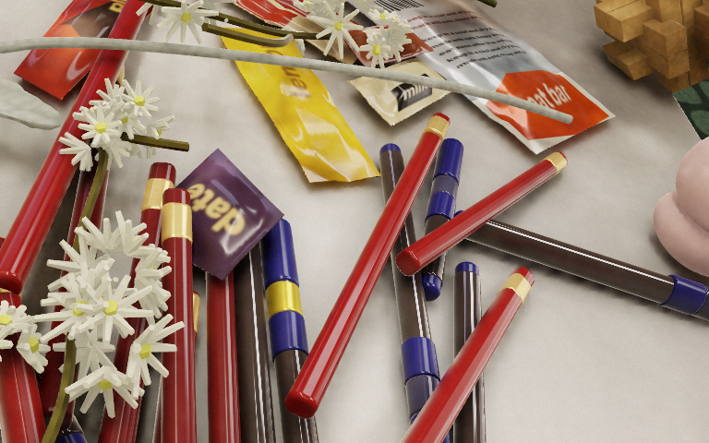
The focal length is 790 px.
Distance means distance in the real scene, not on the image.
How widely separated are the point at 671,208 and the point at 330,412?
15.6 centimetres

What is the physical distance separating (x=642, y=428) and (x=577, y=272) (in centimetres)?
5.4

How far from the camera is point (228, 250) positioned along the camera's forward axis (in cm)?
20.0

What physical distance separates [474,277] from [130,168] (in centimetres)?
10.5

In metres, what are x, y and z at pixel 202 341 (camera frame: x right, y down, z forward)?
(-0.037, 0.030, 0.195)

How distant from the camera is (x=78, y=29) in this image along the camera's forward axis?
0.839ft

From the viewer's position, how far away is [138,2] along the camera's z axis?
0.262 metres

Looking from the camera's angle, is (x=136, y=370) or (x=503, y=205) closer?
(x=136, y=370)

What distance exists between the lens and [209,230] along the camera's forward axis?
204mm

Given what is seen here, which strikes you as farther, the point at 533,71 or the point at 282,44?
the point at 533,71

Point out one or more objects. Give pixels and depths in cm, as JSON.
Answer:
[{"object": "purple packet", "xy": [218, 249], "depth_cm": 20.0}, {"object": "yellow packet", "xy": [291, 101], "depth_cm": 26.6}, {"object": "red chopstick", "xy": [308, 399], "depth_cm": 16.5}, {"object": "grey green leaf stem", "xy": [127, 44], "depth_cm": 22.7}, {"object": "white flower sprig", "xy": [90, 292], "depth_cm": 14.7}, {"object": "dark pen", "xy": [260, 413], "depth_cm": 17.6}]

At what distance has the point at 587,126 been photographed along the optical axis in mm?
329

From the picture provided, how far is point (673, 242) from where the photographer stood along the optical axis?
27.9cm

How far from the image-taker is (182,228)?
19.4 cm

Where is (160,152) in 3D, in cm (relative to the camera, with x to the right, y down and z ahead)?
(-5.8, -2.1, 23.8)

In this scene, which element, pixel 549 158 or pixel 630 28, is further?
pixel 630 28

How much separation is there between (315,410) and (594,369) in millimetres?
106

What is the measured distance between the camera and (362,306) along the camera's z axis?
19.2 cm
